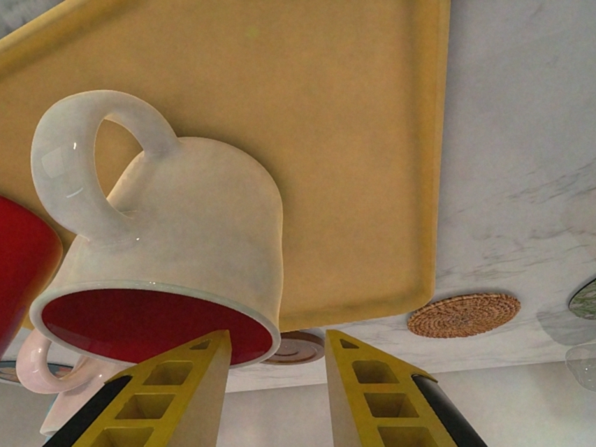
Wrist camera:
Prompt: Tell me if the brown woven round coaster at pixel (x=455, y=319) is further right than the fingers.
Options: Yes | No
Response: Yes

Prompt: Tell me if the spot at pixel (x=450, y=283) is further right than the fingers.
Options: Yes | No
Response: Yes

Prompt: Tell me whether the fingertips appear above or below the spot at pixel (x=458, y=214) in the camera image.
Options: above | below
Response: below

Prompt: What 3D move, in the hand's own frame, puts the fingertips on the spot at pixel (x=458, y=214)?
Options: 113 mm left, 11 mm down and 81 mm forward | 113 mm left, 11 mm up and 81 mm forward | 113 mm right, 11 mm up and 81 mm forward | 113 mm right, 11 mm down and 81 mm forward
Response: 113 mm right, 11 mm up and 81 mm forward

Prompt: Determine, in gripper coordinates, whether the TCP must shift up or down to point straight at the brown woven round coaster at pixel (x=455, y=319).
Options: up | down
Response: down

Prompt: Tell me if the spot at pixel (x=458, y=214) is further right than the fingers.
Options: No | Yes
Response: Yes

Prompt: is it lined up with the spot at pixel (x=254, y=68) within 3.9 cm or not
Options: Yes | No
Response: No

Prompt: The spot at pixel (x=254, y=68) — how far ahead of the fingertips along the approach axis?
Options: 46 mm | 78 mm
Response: 46 mm

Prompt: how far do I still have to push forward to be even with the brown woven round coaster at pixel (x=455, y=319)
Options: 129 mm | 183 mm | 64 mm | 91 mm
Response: 129 mm

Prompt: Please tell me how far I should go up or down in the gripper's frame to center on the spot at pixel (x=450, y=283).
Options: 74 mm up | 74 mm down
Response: 74 mm down

